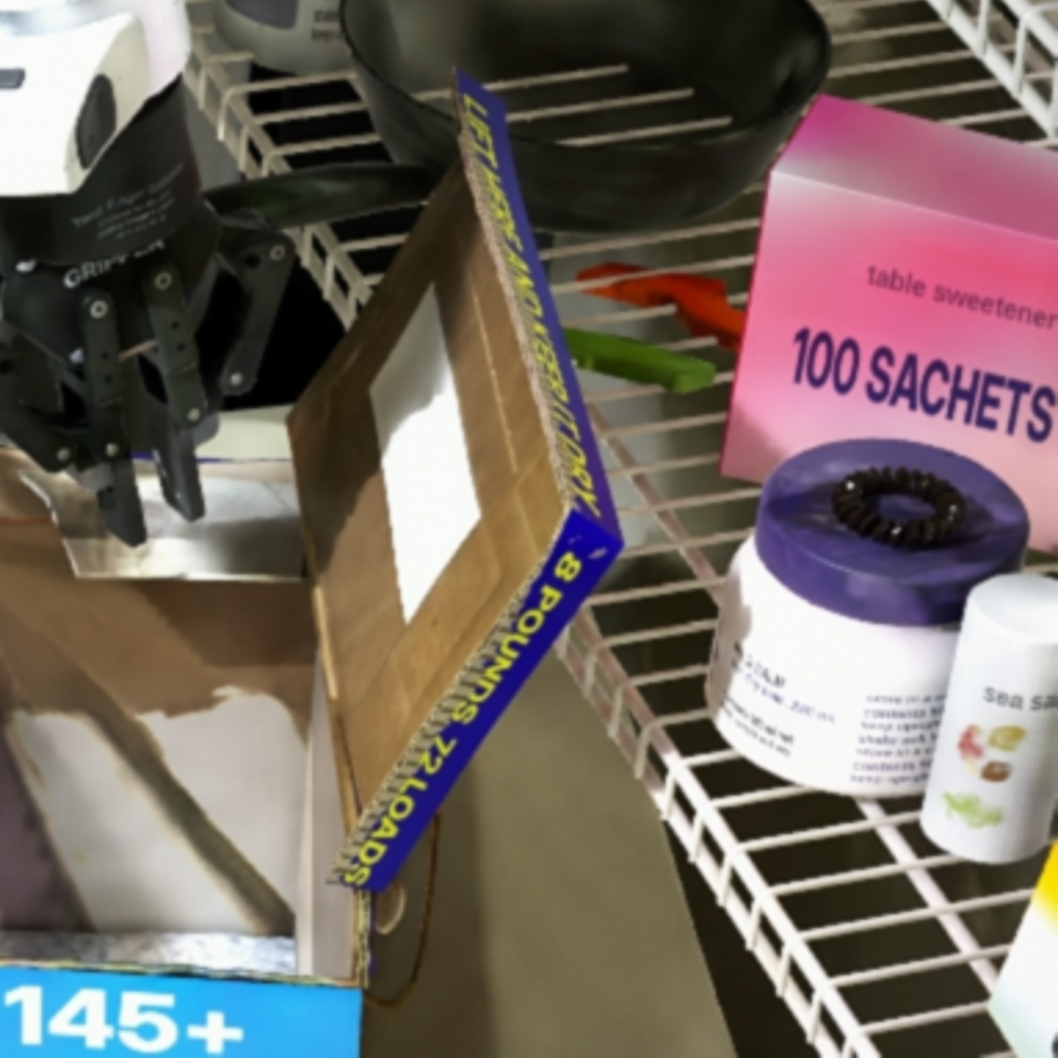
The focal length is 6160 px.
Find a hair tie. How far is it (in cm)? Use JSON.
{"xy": [948, 509], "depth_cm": 202.9}
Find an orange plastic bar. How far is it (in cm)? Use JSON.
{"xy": [697, 316], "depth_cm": 231.9}
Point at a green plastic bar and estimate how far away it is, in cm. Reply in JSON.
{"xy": [622, 363], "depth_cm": 228.4}
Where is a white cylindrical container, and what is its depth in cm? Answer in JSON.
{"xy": [1006, 736], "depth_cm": 199.7}
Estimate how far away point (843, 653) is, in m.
2.027
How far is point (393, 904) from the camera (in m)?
2.382
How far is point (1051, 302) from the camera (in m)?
2.141
